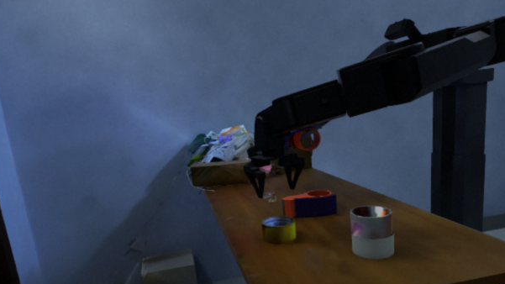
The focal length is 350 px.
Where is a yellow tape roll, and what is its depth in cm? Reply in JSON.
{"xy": [277, 234], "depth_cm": 88.1}
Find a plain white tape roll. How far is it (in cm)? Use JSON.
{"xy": [378, 251], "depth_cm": 74.7}
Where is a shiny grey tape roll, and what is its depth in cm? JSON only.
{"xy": [363, 220], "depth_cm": 74.3}
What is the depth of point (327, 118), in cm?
77.1
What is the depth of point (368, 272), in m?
0.701
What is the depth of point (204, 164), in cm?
162.8
